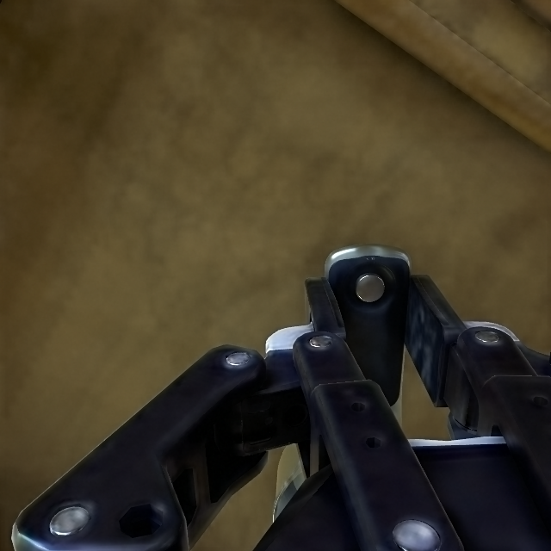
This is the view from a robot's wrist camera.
**Tell me the distance between the spot at (58,269) and the spot at (217,377). Give it in centimeters. No need to be exact.**
~13 cm

**distance from camera to the spot at (217,377) in centimeters? No need to be exact.**
The camera is 11 cm from the spot at (217,377).

**Report the point-to-point distance between the spot at (320,115) and the spot at (450,363). Give it in centimeters. No need to be exact.**
Roughly 11 cm in a straight line.

